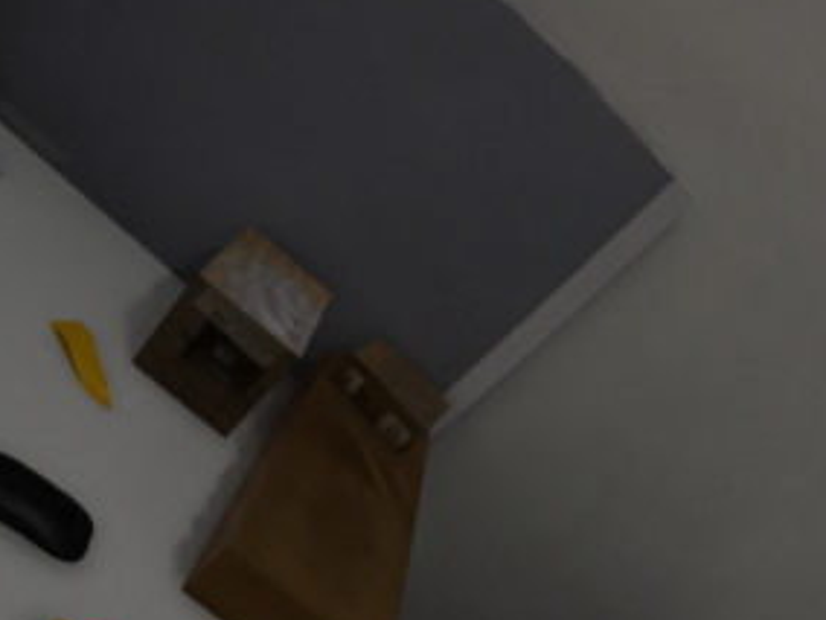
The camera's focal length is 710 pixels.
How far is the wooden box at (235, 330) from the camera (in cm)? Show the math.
True size ~ 13.4 cm
Edge pixels: (186, 290), (286, 372)
Size in pixels = sqrt((286 - 186)**2 + (372 - 290)**2) = 129 px
Depth = focal length * true size / size in pixels = 710 * 13.4 / 129 = 73.8 cm
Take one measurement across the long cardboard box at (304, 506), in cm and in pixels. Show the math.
True size ~ 18.8 cm
Edge pixels: (247, 474), (407, 566)
Size in pixels = sqrt((407 - 247)**2 + (566 - 474)**2) = 185 px
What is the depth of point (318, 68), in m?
0.794
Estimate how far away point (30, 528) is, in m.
0.502
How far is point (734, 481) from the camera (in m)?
0.976
